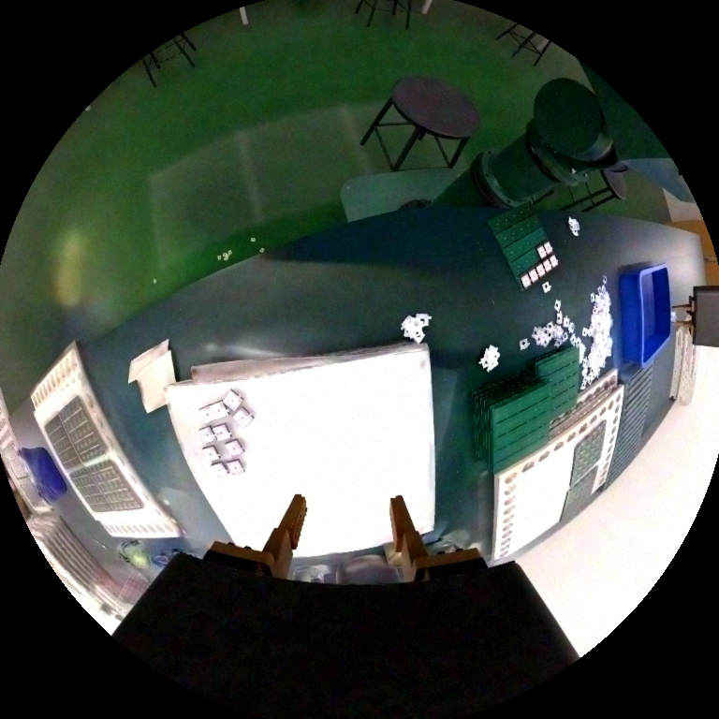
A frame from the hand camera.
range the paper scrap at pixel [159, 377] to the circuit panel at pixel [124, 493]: 28.2 cm.
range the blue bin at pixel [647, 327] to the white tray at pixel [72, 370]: 133.0 cm.
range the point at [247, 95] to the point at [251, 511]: 172.7 cm.
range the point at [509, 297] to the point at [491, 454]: 22.8 cm.
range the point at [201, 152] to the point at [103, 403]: 125.8 cm.
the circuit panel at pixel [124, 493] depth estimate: 28.6 cm.
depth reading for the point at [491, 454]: 31.9 cm.
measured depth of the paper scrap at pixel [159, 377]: 27.1 cm.
